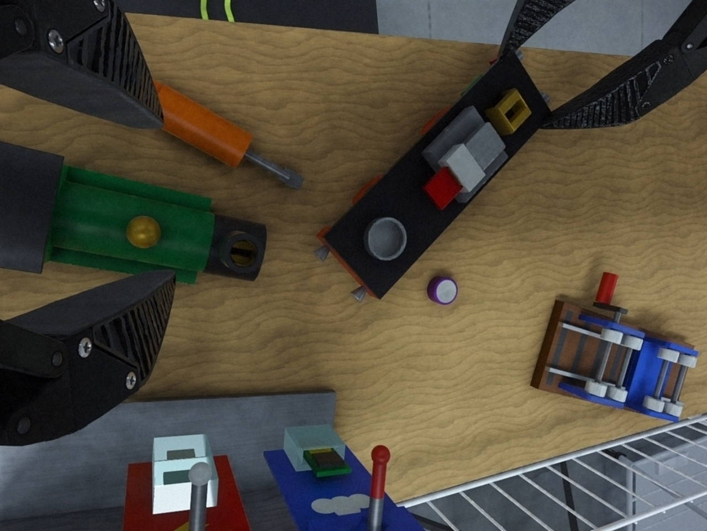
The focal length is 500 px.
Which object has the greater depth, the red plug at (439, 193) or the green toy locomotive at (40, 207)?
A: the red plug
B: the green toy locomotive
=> A
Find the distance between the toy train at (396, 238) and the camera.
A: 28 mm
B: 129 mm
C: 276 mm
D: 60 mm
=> C
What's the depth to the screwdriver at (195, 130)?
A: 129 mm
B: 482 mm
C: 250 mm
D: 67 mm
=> C
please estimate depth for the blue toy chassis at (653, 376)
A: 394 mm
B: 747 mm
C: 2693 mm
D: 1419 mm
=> A
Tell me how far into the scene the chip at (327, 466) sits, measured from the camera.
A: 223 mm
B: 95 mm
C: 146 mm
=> A
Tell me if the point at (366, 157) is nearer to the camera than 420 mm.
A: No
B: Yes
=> B
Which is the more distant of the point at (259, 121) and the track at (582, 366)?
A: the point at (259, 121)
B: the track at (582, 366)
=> B
